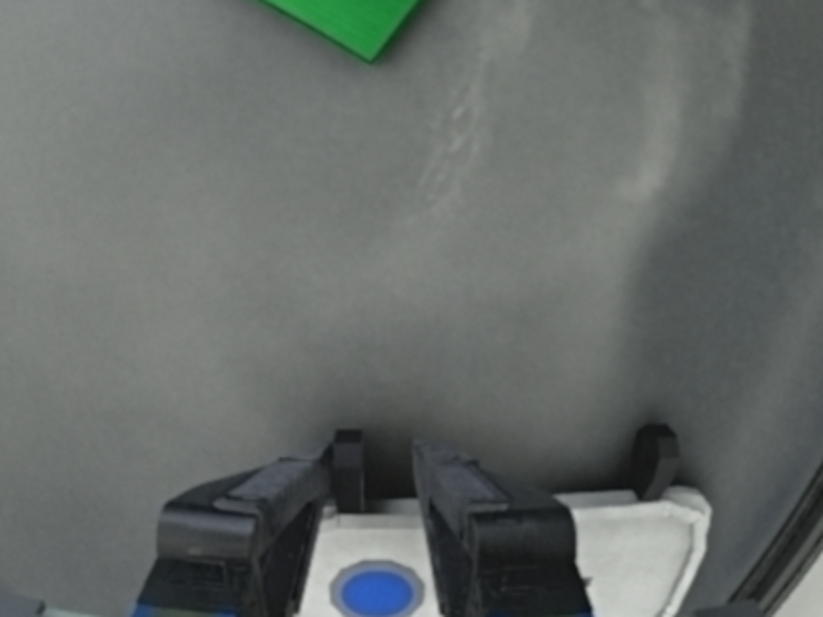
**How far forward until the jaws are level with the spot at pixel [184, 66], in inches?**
0.4 inches

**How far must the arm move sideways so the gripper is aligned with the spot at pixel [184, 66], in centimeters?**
5.2 centimeters left

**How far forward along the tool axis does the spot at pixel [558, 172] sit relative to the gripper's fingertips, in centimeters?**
0.9 centimeters

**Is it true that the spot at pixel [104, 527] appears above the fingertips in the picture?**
no

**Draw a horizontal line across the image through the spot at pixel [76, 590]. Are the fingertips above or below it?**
above

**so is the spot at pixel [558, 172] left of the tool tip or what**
no

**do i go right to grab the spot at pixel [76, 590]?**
no

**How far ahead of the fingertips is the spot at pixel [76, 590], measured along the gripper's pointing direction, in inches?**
0.3 inches

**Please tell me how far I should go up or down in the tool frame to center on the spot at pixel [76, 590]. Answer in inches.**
3.3 inches down

